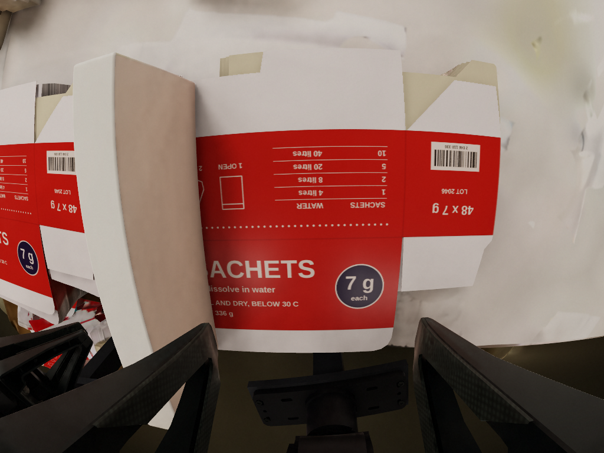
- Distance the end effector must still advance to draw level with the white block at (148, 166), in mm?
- Around 84 millimeters.
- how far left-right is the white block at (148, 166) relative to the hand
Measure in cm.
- Left 9.3 centimeters.
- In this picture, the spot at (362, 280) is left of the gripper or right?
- Right.
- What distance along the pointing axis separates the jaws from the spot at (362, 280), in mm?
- Around 146 millimeters.
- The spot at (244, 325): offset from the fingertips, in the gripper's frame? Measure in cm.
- Left 6.1 centimeters / down 12.0 centimeters / forward 14.2 centimeters.
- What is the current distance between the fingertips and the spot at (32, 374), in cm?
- Around 21.4 centimeters.
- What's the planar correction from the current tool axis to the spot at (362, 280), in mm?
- Right 43 millimeters / down 70 millimeters.
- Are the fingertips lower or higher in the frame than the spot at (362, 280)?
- Lower.
